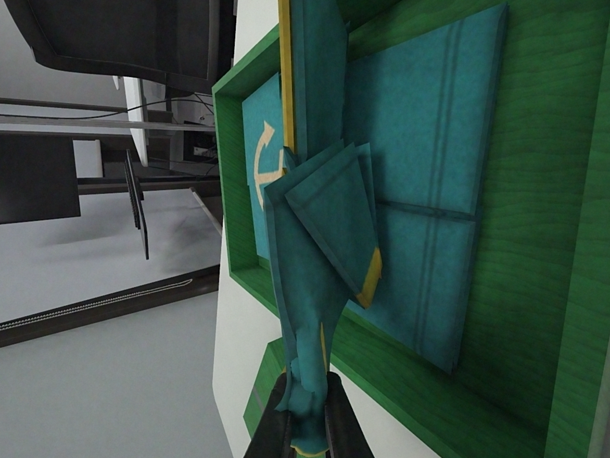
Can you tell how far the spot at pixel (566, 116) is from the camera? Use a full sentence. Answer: The distance between the lens and the spot at pixel (566, 116) is 0.091 m.
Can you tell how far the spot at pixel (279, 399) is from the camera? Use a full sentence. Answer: The distance between the lens and the spot at pixel (279, 399) is 0.076 m.
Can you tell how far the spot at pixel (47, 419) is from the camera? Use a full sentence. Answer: The distance between the lens and the spot at pixel (47, 419) is 0.898 m.
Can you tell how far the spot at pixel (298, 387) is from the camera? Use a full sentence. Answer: The distance between the lens and the spot at pixel (298, 387) is 0.075 m.
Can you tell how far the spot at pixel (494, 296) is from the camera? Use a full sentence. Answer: The distance between the lens and the spot at pixel (494, 296) is 0.118 m.
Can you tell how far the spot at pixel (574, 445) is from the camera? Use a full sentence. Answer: The distance between the lens and the spot at pixel (574, 445) is 0.076 m.
